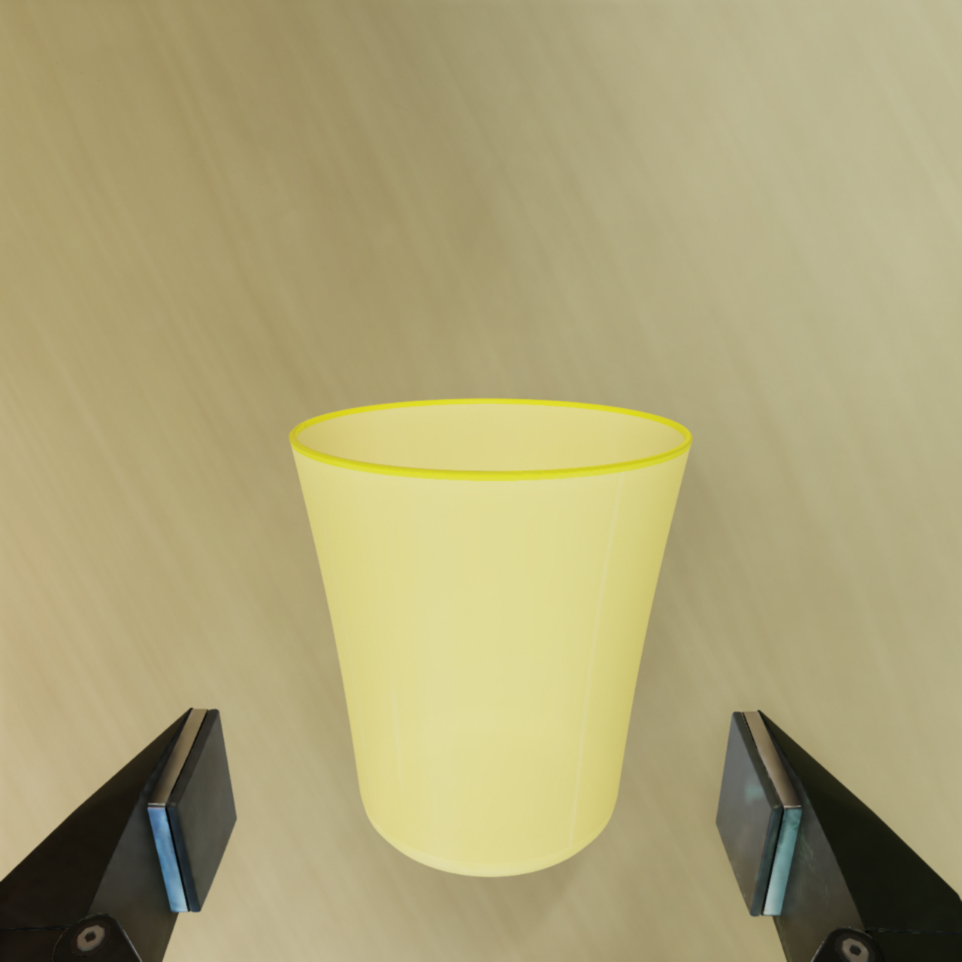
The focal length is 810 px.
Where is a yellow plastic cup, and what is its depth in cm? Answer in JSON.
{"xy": [519, 509], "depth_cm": 12.4}
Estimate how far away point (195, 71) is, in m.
0.206
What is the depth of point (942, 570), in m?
0.178
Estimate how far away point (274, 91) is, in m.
0.201
